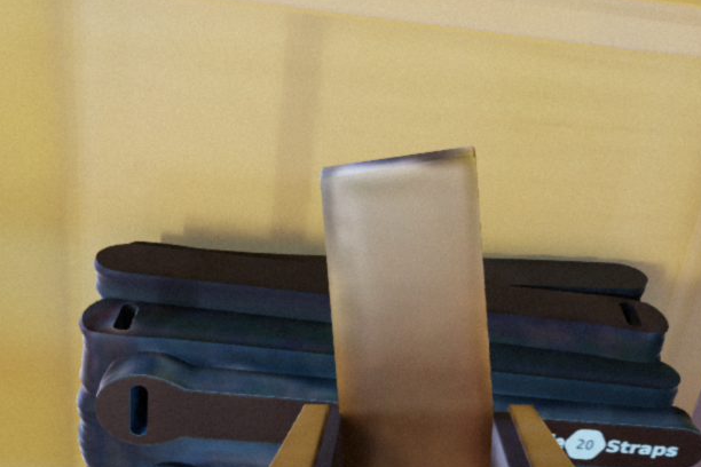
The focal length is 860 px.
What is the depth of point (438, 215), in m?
0.124
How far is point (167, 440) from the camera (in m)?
0.275
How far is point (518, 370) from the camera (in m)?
0.288
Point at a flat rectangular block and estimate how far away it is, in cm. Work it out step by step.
Position in the image: (427, 206)
Endpoints: (334, 355), (489, 344)
Span in pixels = √((489 − 334)² + (355 − 344)²) = 155 px
Actual span ≈ 2.4 cm
Distance from the camera = focal length × actual span / span in pixels = 860 × 2.4 / 155 = 13.3 cm
